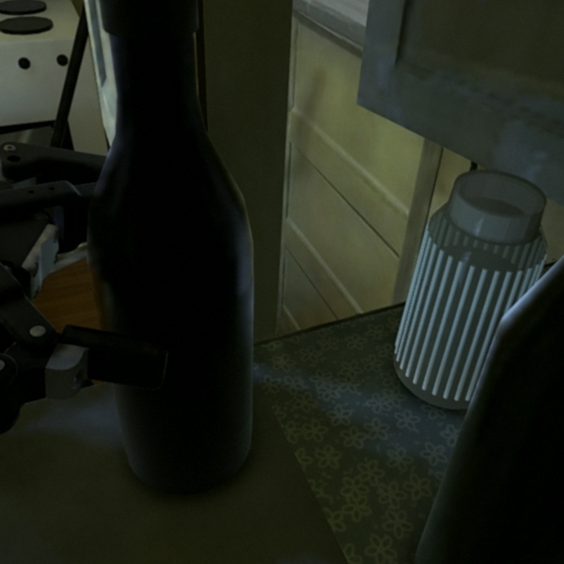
* **the spot at pixel (300, 443) or the dark green bottle at (196, 439) in front:** The dark green bottle at (196, 439).
* **farther from camera (the spot at pixel (550, 79) vs the spot at pixel (61, 101)):** The spot at pixel (61, 101).
* **farther-by the spot at pixel (449, 166) vs the spot at pixel (221, 186):** 64.5 centimetres.
* **far object the spot at pixel (298, 206) vs the spot at pixel (316, 425):** The spot at pixel (298, 206).
